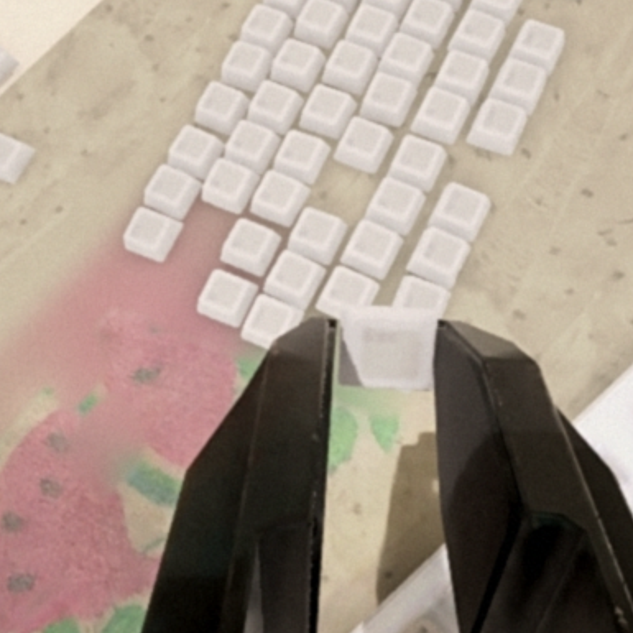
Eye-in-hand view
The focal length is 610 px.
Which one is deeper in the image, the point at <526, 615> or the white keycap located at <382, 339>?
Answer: The white keycap located at <382, 339>
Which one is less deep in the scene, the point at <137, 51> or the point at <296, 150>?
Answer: The point at <296, 150>
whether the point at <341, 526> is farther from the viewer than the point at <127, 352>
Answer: No
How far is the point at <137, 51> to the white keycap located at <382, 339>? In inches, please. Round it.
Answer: 8 inches
